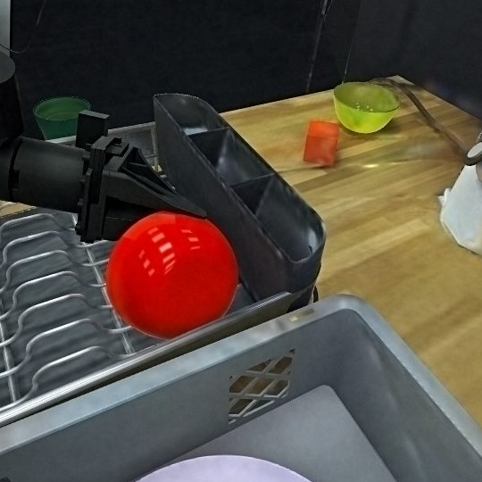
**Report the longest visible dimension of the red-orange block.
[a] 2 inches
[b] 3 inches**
b

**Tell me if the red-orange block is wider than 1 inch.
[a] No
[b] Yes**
b

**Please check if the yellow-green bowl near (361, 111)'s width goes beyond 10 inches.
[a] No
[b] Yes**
a

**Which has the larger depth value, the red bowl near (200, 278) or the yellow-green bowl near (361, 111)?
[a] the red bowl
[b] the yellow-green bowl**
b

